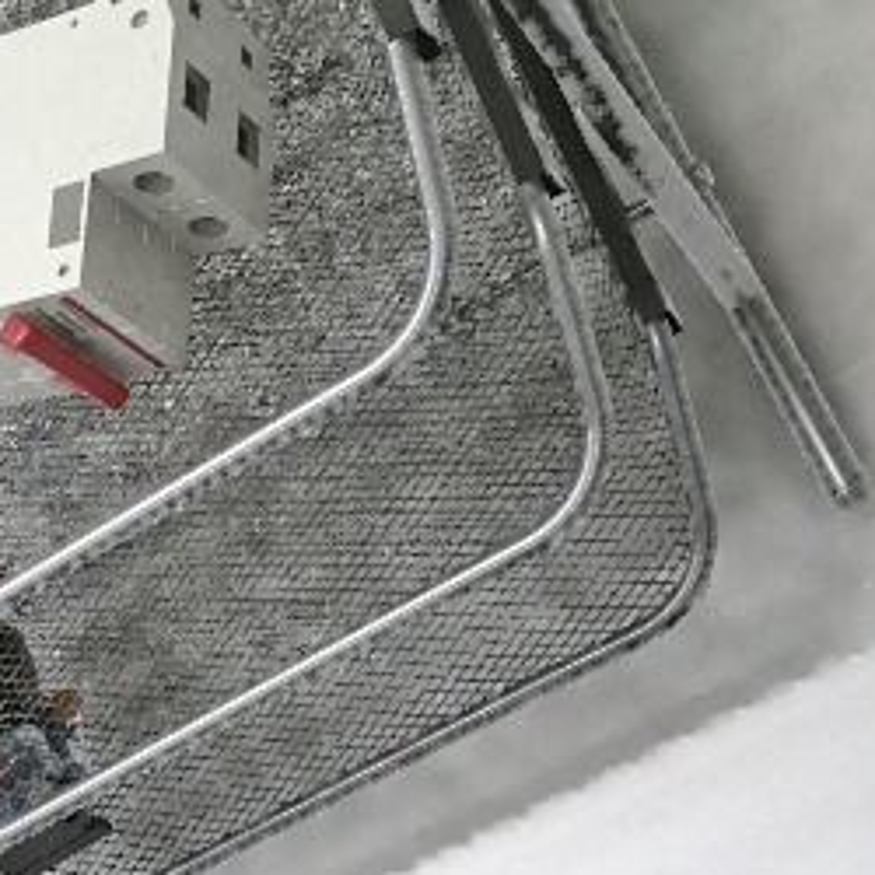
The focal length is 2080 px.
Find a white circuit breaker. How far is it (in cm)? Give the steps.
Pixel: (134, 120)
Edges: (53, 395), (67, 11)
Size in pixels = √((67 - 53)² + (395 - 11)²) = 384 px
Actual size ≈ 7.2 cm
Depth = focal length × actual size / size in pixels = 2080 × 7.2 / 384 = 39.0 cm
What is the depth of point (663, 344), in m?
0.436
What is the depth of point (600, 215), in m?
0.451
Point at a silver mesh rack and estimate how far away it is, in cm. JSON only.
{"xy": [558, 57], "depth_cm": 43.6}
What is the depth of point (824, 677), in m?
0.473
